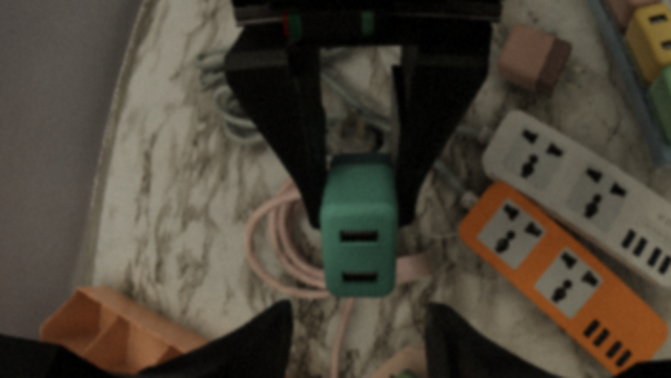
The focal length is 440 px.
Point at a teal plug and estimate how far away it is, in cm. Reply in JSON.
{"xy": [357, 252], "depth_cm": 15.2}
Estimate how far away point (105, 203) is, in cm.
46.1
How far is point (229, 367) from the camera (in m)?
0.086
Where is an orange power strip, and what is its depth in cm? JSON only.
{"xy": [635, 327], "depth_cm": 24.5}
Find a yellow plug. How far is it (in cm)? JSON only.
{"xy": [647, 37], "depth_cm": 20.2}
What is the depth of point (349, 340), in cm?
34.9
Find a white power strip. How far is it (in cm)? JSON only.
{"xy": [563, 182], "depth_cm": 26.2}
